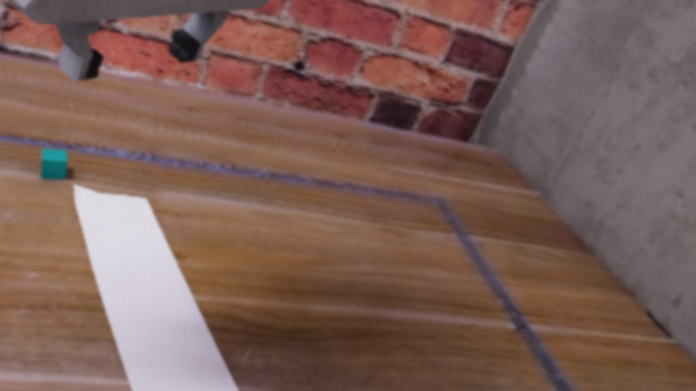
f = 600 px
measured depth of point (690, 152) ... 79.6 centimeters
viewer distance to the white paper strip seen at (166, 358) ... 48.8 centimeters
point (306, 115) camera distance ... 104.4 centimeters
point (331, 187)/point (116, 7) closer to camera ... Point (116, 7)
